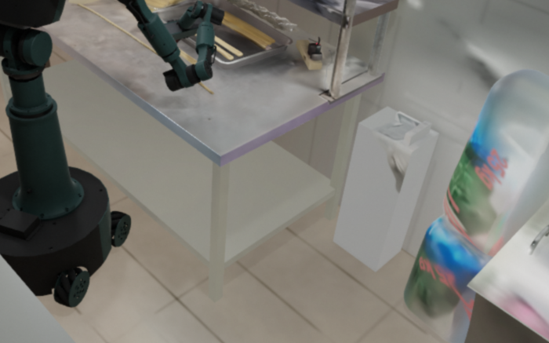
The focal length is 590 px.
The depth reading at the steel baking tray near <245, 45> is 2.29 metres.
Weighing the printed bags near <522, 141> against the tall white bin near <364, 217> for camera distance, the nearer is the printed bags.
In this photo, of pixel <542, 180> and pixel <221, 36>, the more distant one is pixel <221, 36>.
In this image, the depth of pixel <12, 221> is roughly 2.10 metres.
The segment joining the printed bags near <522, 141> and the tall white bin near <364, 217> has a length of 0.83 metres.
